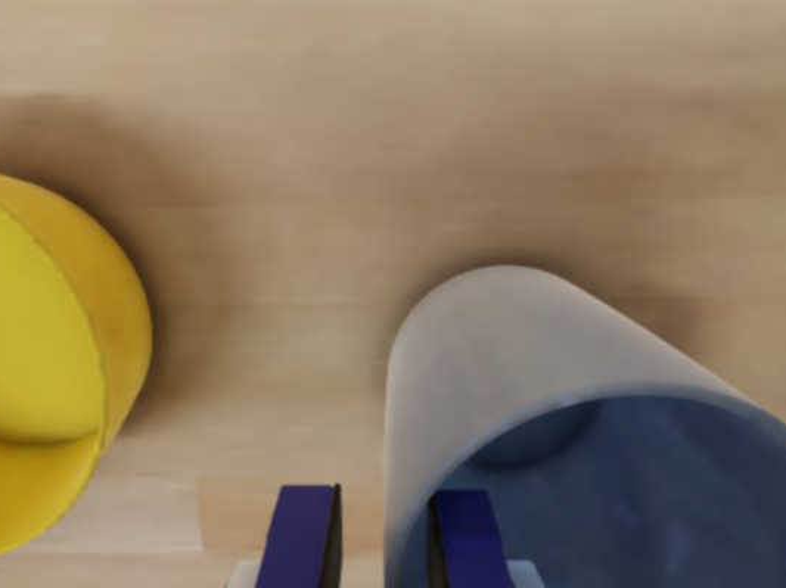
What's the distance from the claw tips to the spot at pixel (721,432)? [inches] Tell me briefly.
Approximately 3.0 inches.
